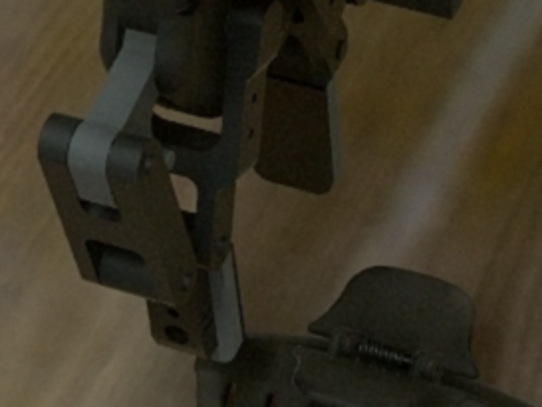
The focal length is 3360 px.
In terms of distance to the camera, between the surface at (x=235, y=36) and the surface at (x=513, y=197) the larger belongs to the surface at (x=513, y=197).
The distance between the lens and the surface at (x=209, y=274) is 0.790 meters.
The distance of the surface at (x=525, y=32) from the surface at (x=513, y=197) is about 0.067 meters.
Checking the surface at (x=231, y=32) against the surface at (x=525, y=32), the farther from the camera turns out to be the surface at (x=525, y=32).
The surface at (x=451, y=372) sits 0.837 meters from the camera.
From the surface at (x=231, y=32) to the surface at (x=451, y=372) it is 0.131 meters.
The direct distance between the surface at (x=247, y=80) and the surface at (x=209, y=274) works out to 0.059 meters.
